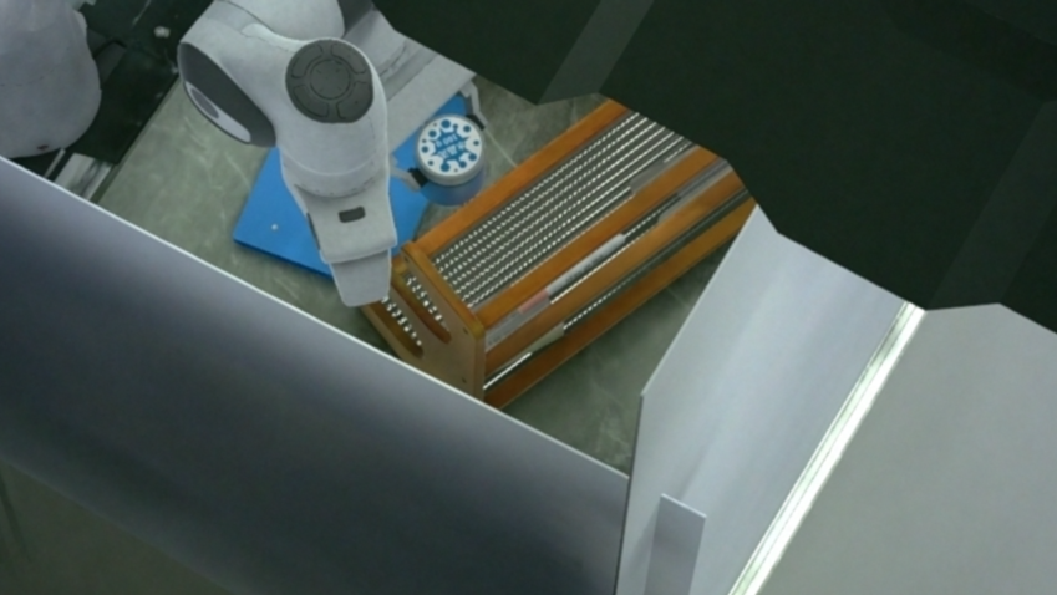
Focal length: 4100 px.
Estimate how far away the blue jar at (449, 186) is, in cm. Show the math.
True size ~ 6.0 cm
Opposite edges: (422, 194), (484, 178)
Apparent size = sqrt((484 - 422)**2 + (194 - 178)**2) = 64 px
Depth = focal length * true size / apparent size = 4100 * 6.0 / 64 = 384.4 cm
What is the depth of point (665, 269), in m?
3.909
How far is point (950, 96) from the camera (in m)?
1.872
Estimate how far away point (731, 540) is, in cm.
360.7
